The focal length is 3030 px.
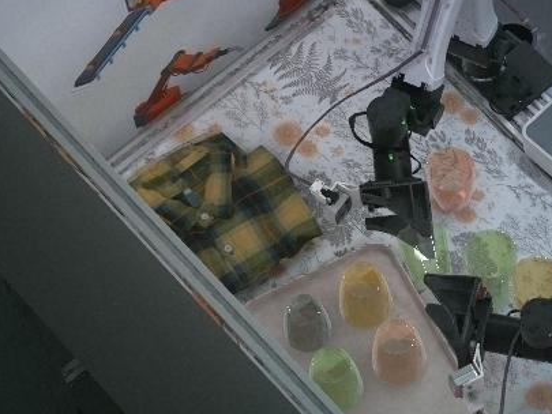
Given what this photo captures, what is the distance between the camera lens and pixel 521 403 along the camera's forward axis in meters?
4.64

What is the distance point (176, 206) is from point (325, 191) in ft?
1.20

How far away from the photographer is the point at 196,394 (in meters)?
4.15

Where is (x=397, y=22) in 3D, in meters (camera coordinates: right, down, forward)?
(0.199, -0.303, 4.970)

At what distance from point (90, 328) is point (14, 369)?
1.08 m

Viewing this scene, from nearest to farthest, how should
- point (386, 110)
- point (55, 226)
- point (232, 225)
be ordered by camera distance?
point (55, 226)
point (386, 110)
point (232, 225)

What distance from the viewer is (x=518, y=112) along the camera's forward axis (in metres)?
4.86

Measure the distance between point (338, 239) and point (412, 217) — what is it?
34.3 cm

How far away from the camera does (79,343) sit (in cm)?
471.1

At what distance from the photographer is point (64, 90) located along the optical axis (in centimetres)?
471.8

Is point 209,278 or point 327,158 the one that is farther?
point 327,158

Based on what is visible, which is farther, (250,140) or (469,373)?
(250,140)

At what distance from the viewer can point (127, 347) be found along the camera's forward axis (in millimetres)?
4373

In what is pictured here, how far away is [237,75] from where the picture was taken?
5008 millimetres

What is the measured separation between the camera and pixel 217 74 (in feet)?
16.46

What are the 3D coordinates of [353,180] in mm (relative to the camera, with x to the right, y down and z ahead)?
(124, -42, 4842)

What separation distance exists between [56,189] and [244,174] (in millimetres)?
839
